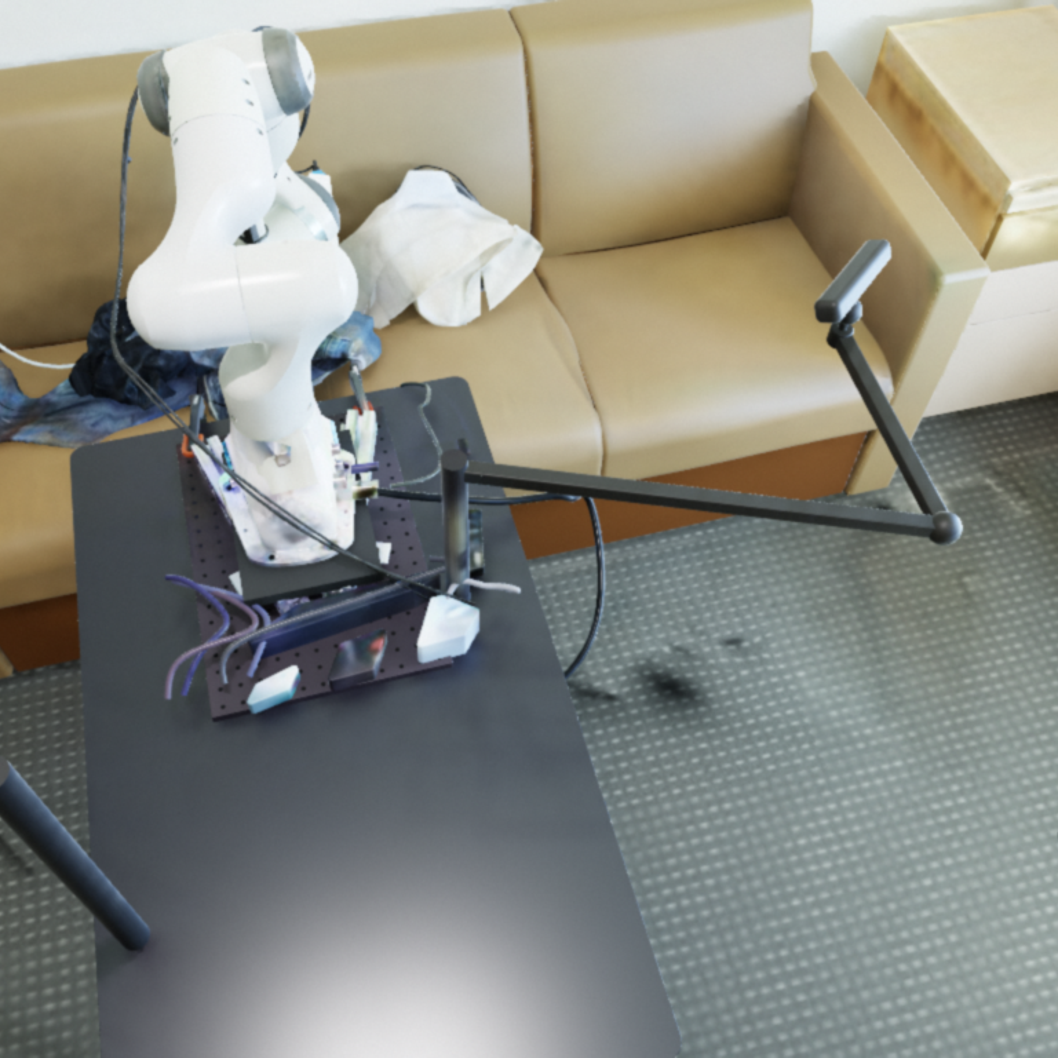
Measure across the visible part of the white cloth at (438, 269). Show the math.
Actual span ≈ 26.8 cm
Opposite edges: (375, 209), (480, 309)
Span in pixels = √((480 - 375)² + (309 - 209)²) = 145 px
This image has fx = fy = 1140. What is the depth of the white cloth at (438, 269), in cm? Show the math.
Distance = focal length × actual span / span in pixels = 1140 × 26.8 / 145 = 210.7 cm
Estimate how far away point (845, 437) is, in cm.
234.4
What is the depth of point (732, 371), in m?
2.182
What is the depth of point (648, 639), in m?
2.340
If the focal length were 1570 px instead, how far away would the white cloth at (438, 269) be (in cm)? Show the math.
Distance = focal length × actual span / span in pixels = 1570 × 26.8 / 145 = 290.2 cm
